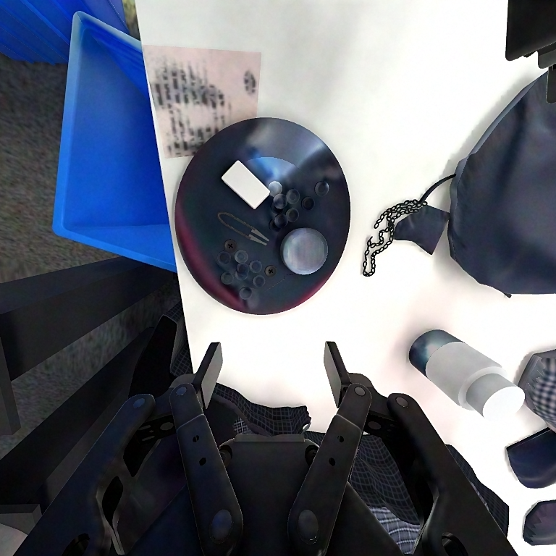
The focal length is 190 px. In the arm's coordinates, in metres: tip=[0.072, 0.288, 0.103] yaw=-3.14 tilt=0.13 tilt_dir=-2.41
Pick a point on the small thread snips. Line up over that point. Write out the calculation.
Small thread snips: pixel (254, 230)
Spot straight below the gripper: (266, 287)
Error right in the picture ≈ -0.016 m
Error up in the picture ≈ 0.086 m
Picture right, in the arm's axes = (cos(yaw), sin(yaw)) = (cos(-3.14), sin(-3.14)) = (-1.000, -0.002)
Picture up, in the arm's axes = (-sin(yaw), cos(yaw)) = (0.002, -1.000)
Move = error right × picture right + error up × picture up = -0.016 × (-1.000, -0.002) + 0.086 × (0.002, -1.000) = (0.016, -0.086) m
Goal = tip + move = (0.072, 0.288) + (0.016, -0.086) = (0.088, 0.202) m
Length of the move = √(0.016² + (-0.086)²) = 0.087 m
Lined up already (within 0.02 m)? 0.087 ≥ 0.02, so no
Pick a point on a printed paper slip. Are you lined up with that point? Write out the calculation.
Printed paper slip: pixel (226, 93)
Spot straight below the gripper: (266, 287)
Error right in the picture ≈ -0.046 m
Error up in the picture ≈ 0.245 m
Picture right, in the arm's axes = (cos(yaw), sin(yaw)) = (cos(-3.14), sin(-3.14)) = (-1.000, -0.002)
Picture up, in the arm's axes = (-sin(yaw), cos(yaw)) = (0.002, -1.000)
Move = error right × picture right + error up × picture up = -0.046 × (-1.000, -0.002) + 0.245 × (0.002, -1.000) = (0.046, -0.245) m
Goal = tip + move = (0.072, 0.288) + (0.046, -0.245) = (0.118, 0.043) m
Length of the move = √(0.046² + (-0.245)²) = 0.249 m
Lined up (within 0.02 m)? 0.249 ≥ 0.02, so no
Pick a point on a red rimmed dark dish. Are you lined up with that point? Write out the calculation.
Red rimmed dark dish: pixel (285, 142)
Spot straight below the gripper: (266, 287)
Error right in the picture ≈ 0.026 m
Error up in the picture ≈ 0.195 m
Picture right, in the arm's axes = (cos(yaw), sin(yaw)) = (cos(-3.14), sin(-3.14)) = (-1.000, -0.002)
Picture up, in the arm's axes = (-sin(yaw), cos(yaw)) = (0.002, -1.000)
Move = error right × picture right + error up × picture up = 0.026 × (-1.000, -0.002) + 0.195 × (0.002, -1.000) = (-0.026, -0.195) m
Goal = tip + move = (0.072, 0.288) + (-0.026, -0.195) = (0.046, 0.093) m
Length of the move = √((-0.026)² + (-0.195)²) = 0.197 m
Lined up (within 0.02 m)? 0.197 ≥ 0.02, so no
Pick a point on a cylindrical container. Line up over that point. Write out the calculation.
Cylindrical container: pixel (460, 379)
Spot straight below the gripper: (266, 287)
Error right in the picture ≈ 0.272 m
Error up in the picture ≈ -0.117 m
Picture right, in the arm's axes = (cos(yaw), sin(yaw)) = (cos(-3.14), sin(-3.14)) = (-1.000, -0.002)
Picture up, in the arm's axes = (-sin(yaw), cos(yaw)) = (0.002, -1.000)
Move = error right × picture right + error up × picture up = 0.272 × (-1.000, -0.002) + (-0.117) × (0.002, -1.000) = (-0.272, 0.116) m
Goal = tip + move = (0.072, 0.288) + (-0.272, 0.116) = (-0.200, 0.404) m
Length of the move = √((-0.272)² + 0.116²) = 0.296 m
Lined up already (within 0.02 m)? 0.296 ≥ 0.02, so no
